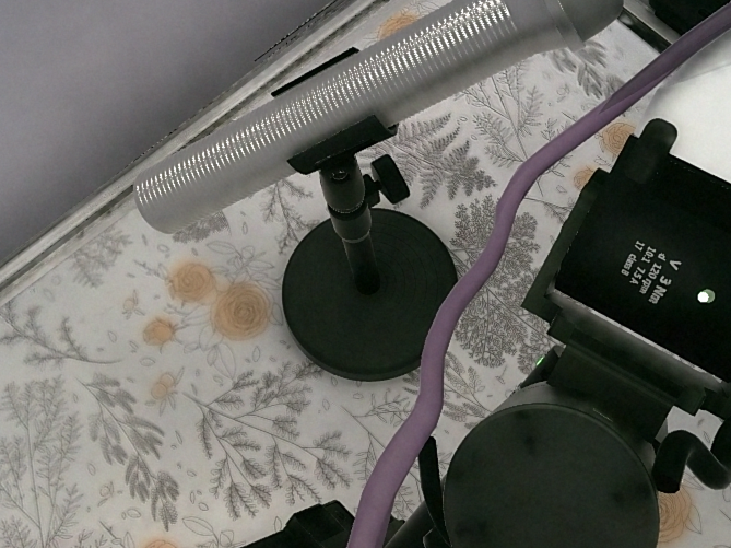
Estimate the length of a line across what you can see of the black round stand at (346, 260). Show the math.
Actual size ≈ 10.3 cm
Edge pixels: (281, 287), (429, 228)
Size in the image = √((429 − 281)² + (287 − 228)²) = 159 px
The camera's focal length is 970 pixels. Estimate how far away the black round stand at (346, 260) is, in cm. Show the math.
Depth = focal length × actual size / size in the image = 970 × 10.3 / 159 = 62.8 cm
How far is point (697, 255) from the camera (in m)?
0.310
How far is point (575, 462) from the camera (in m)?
0.255
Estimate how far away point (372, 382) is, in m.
0.612
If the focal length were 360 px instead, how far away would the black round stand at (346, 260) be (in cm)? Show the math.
Depth = focal length × actual size / size in the image = 360 × 10.3 / 159 = 23.3 cm
